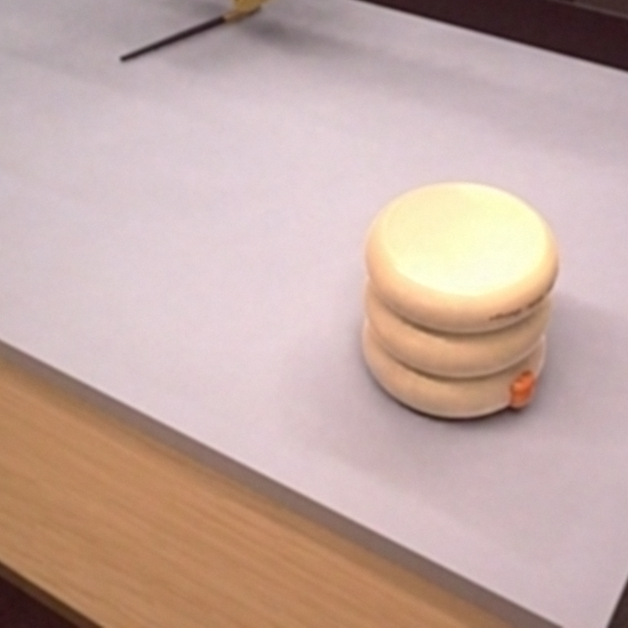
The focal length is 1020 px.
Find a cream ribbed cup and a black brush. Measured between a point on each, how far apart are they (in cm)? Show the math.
Cream ribbed cup: pixel (485, 285), depth ~ 50.8 cm
Black brush: pixel (153, 46), depth ~ 89.2 cm
Gap across the image ~ 29.7 cm
Depth gap = 89.2 - 50.8 = 38.4 cm
Total distance = sqrt(gap across the image**2 + depth gap**2) = sqrt(29.7**2 + 38.4**2) = 48.5 cm
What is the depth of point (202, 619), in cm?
49.4
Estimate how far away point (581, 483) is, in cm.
53.1
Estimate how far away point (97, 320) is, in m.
0.63
